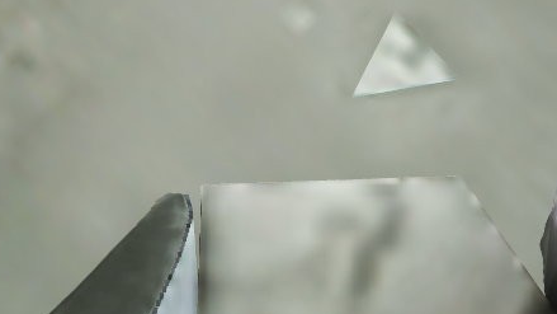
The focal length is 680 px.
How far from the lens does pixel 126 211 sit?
6.21 inches

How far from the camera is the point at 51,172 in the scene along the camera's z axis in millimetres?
159

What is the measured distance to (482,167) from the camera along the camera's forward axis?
0.157 m

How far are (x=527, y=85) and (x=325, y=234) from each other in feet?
0.311

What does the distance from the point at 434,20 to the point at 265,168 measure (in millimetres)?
52

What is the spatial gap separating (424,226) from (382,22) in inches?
3.42

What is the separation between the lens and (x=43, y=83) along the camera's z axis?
0.161m

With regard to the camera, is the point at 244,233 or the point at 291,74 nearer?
the point at 244,233

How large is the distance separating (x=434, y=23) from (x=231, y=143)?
55mm

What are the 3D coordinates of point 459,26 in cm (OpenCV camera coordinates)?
(4.2, -3.0, 15.9)

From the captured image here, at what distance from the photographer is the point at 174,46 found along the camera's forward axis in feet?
0.527

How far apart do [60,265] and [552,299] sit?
11.2cm

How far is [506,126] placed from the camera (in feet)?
0.516

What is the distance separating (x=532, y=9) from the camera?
0.523ft

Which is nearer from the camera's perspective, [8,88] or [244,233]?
[244,233]

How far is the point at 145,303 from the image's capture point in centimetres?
5.4

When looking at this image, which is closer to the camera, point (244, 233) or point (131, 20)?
point (244, 233)

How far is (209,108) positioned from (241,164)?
0.59 inches

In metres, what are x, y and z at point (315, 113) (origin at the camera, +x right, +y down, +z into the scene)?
(0.009, -0.010, 0.159)

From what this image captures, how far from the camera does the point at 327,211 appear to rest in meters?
0.083

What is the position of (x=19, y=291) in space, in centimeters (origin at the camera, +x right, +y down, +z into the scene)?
(-6.0, 3.1, 15.7)
